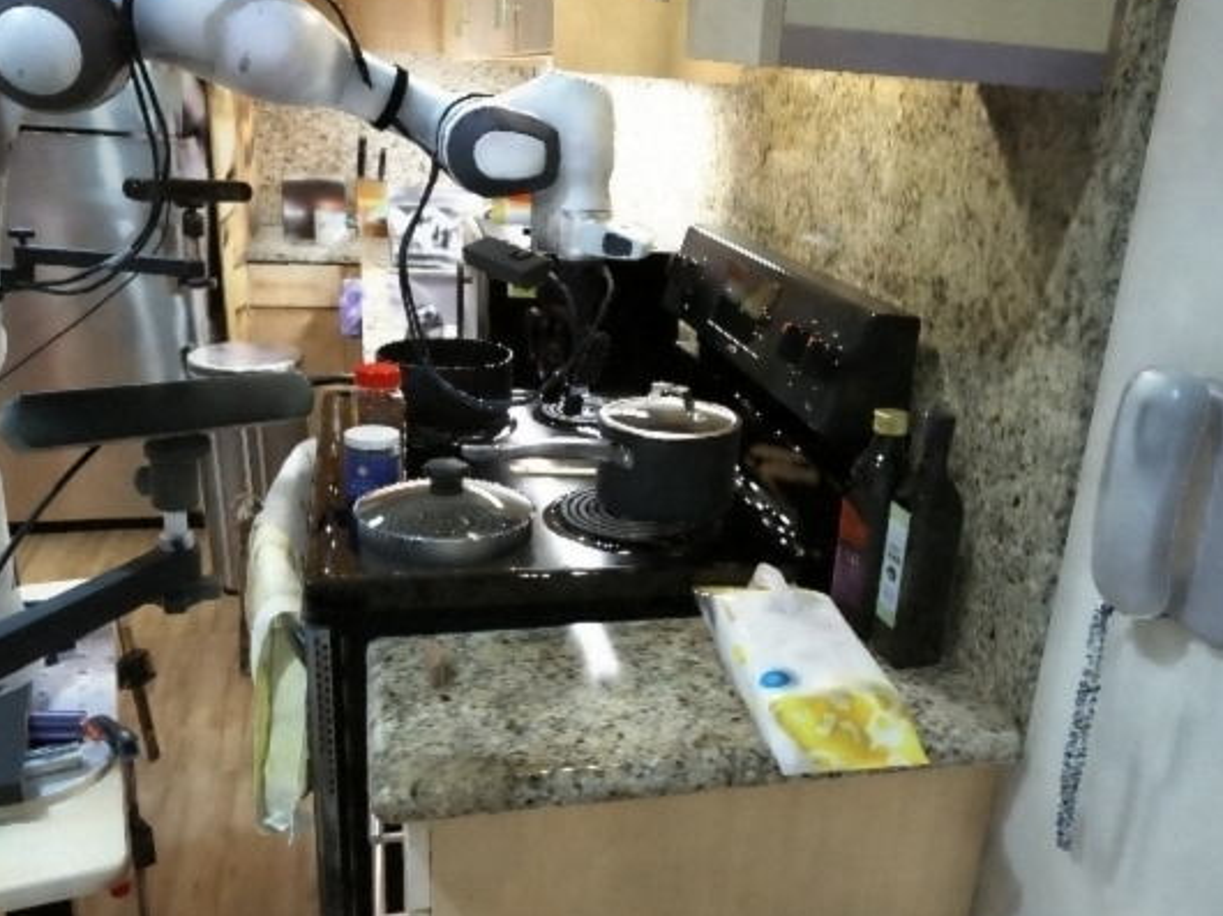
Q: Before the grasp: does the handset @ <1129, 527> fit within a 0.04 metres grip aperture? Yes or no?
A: no
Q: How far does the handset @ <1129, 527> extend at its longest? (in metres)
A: approx. 0.189 metres
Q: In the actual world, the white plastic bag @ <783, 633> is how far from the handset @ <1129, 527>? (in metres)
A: approx. 0.387 metres
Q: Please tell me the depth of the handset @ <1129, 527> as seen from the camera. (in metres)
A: approx. 0.841 metres
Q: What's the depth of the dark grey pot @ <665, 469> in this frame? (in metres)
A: approx. 1.331 metres
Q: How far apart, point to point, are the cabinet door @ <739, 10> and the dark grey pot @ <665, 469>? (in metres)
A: approx. 0.560 metres
